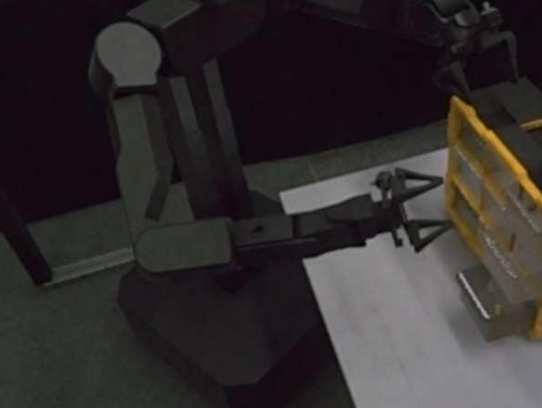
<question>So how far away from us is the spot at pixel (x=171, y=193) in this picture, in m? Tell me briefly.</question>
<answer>The camera sees the spot at pixel (x=171, y=193) at a depth of 2.67 metres.</answer>
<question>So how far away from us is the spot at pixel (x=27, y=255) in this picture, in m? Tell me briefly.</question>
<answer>The camera sees the spot at pixel (x=27, y=255) at a depth of 2.24 metres.</answer>
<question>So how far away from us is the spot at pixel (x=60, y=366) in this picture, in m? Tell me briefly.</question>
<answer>The camera sees the spot at pixel (x=60, y=366) at a depth of 2.10 metres.</answer>
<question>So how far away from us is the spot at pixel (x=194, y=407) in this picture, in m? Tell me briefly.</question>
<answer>The camera sees the spot at pixel (x=194, y=407) at a depth of 1.91 metres.</answer>
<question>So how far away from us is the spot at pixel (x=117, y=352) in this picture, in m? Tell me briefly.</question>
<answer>The camera sees the spot at pixel (x=117, y=352) at a depth of 2.11 metres.</answer>
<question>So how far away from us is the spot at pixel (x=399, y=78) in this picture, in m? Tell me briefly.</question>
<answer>The camera sees the spot at pixel (x=399, y=78) at a depth of 2.54 metres.</answer>
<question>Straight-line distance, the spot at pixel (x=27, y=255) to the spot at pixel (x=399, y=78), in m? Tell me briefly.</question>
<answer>From the spot at pixel (x=27, y=255) to the spot at pixel (x=399, y=78) it is 1.53 metres.</answer>
